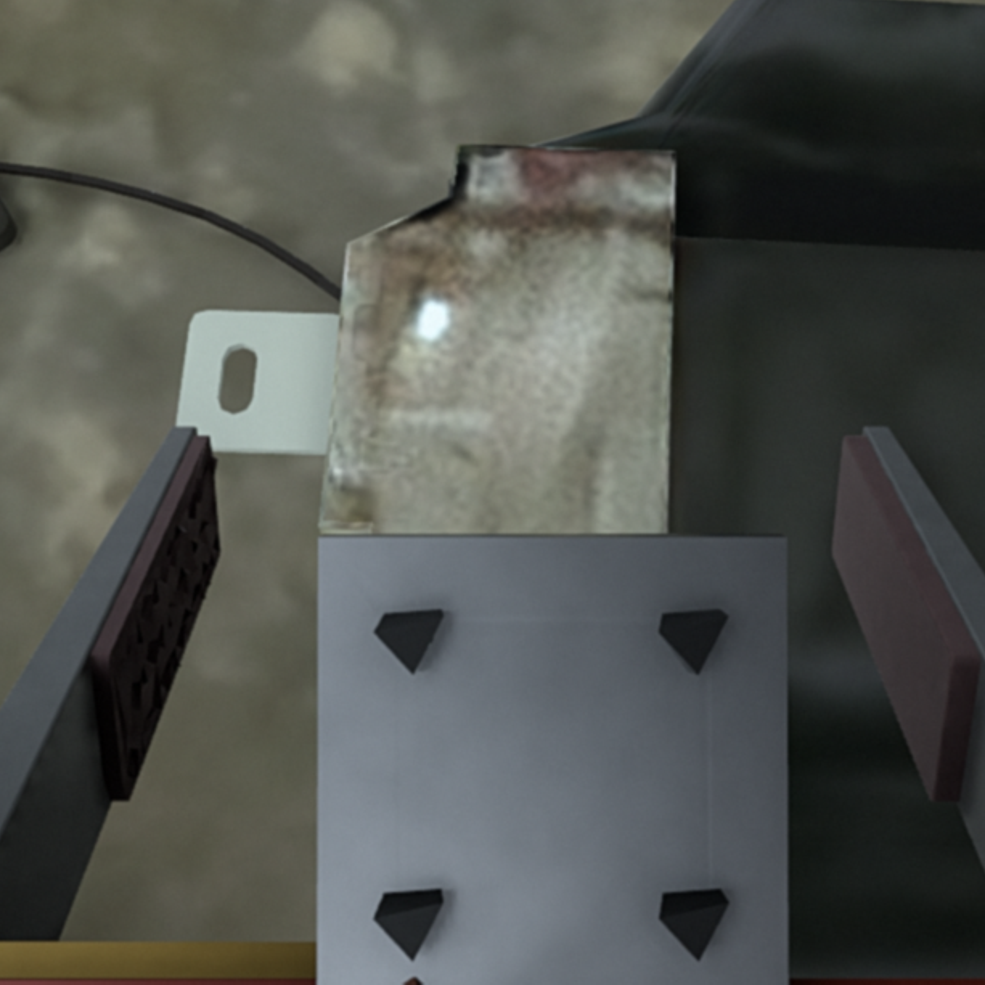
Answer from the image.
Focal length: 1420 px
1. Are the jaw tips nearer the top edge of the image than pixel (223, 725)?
Yes
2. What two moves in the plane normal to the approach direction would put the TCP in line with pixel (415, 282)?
2.0 centimeters to the left, then 1.1 centimeters up
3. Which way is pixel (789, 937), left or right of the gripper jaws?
Right
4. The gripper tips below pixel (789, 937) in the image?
No
